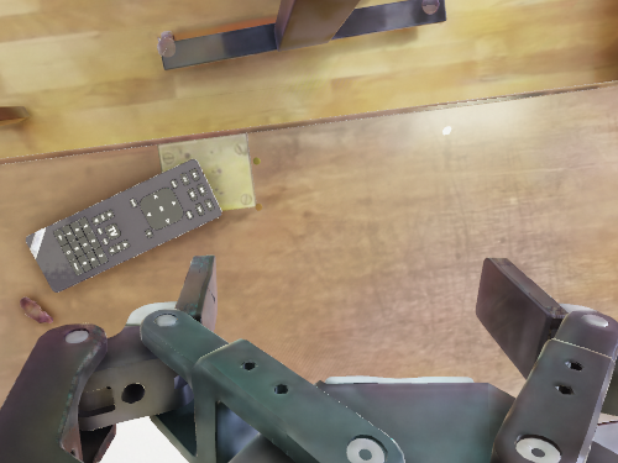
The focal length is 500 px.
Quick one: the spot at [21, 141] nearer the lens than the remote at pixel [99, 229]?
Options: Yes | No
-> No
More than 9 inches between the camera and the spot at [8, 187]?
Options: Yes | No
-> Yes
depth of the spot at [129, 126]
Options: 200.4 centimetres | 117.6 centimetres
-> 117.6 centimetres
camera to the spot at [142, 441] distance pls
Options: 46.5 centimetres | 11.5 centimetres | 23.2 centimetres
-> 46.5 centimetres
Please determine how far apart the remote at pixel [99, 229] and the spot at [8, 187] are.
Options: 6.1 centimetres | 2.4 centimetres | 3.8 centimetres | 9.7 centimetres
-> 9.7 centimetres
